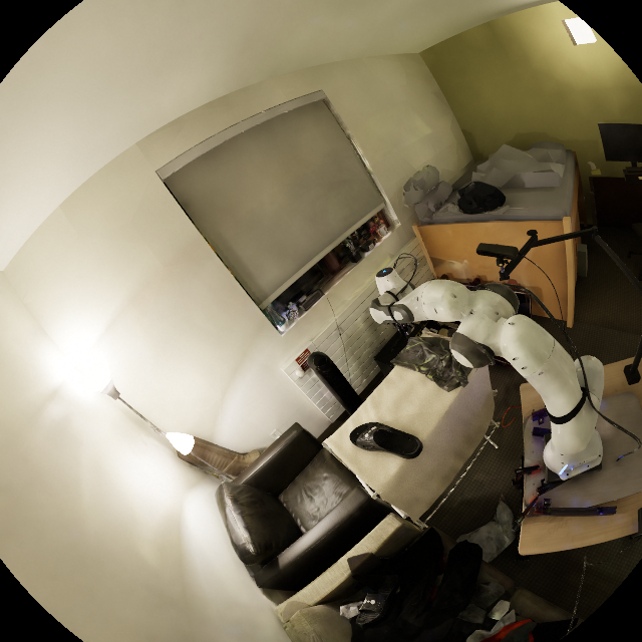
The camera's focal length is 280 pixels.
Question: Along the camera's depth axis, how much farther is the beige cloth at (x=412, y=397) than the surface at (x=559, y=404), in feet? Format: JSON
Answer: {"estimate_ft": 2.0}

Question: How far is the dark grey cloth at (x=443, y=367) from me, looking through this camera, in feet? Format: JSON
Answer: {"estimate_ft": 3.3}

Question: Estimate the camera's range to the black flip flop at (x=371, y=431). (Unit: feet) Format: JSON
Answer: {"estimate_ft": 3.0}

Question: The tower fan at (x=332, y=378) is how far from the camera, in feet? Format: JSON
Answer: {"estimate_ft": 6.1}

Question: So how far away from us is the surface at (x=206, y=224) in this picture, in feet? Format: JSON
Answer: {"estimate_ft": 5.2}

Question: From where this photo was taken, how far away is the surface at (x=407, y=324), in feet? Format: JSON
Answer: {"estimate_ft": 3.6}

